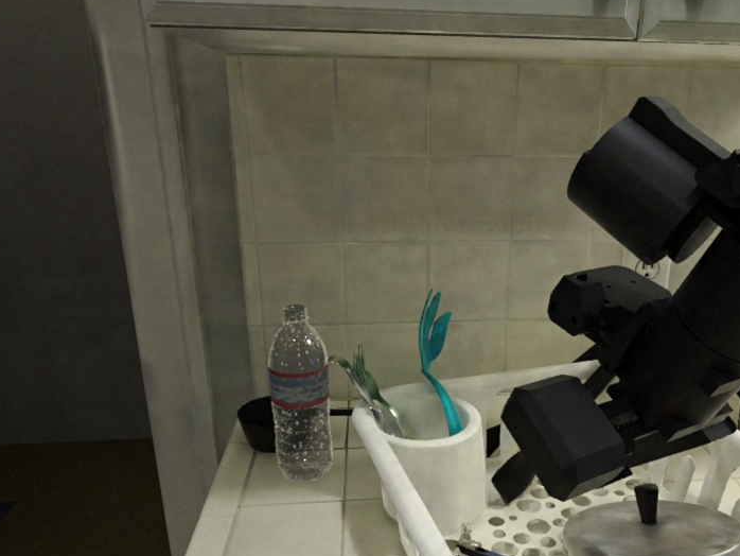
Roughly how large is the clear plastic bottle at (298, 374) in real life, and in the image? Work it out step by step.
Physical size ~ 19.4 cm
Opposite edges: (294, 304), (305, 481)
Apparent size = sqrt((305 - 294)**2 + (481 - 304)**2) = 177 px
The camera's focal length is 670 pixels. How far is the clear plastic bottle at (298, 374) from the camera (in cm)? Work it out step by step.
Distance = focal length * physical size / apparent size = 670 * 19.4 / 177 = 73.4 cm
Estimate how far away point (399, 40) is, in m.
0.59
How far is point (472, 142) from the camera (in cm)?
84.6
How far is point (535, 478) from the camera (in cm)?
73.8
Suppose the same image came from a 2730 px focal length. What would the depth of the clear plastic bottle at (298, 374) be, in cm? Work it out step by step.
Distance = focal length * physical size / apparent size = 2730 * 19.4 / 177 = 299.2 cm
